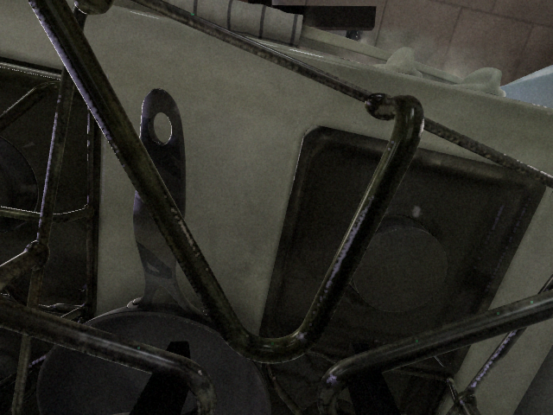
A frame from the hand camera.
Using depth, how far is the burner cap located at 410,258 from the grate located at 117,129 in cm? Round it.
24
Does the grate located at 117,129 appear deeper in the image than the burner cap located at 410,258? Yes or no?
no
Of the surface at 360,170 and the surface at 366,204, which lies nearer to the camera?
surface at 366,204
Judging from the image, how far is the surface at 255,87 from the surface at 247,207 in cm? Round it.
10
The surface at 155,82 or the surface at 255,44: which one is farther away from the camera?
surface at 155,82
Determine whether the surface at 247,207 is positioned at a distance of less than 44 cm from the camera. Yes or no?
yes
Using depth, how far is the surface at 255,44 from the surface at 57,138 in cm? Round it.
8
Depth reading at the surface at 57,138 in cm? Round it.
9
